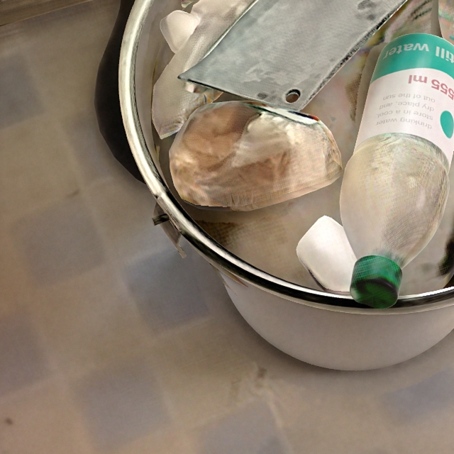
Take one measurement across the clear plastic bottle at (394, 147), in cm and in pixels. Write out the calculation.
Physical size ~ 6.1 cm
Edge pixels: (356, 139), (451, 159)
Size in pixels = sqrt((451 - 356)**2 + (159 - 139)**2) = 97 px
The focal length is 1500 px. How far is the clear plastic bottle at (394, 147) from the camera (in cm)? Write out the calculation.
Distance = focal length * physical size / size in pixels = 1500 * 6.1 / 97 = 94.3 cm
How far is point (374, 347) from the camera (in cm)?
109.5
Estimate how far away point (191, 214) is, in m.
1.009
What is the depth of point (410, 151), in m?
0.923
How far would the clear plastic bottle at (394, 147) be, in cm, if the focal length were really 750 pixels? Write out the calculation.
Distance = focal length * physical size / size in pixels = 750 * 6.1 / 97 = 47.2 cm
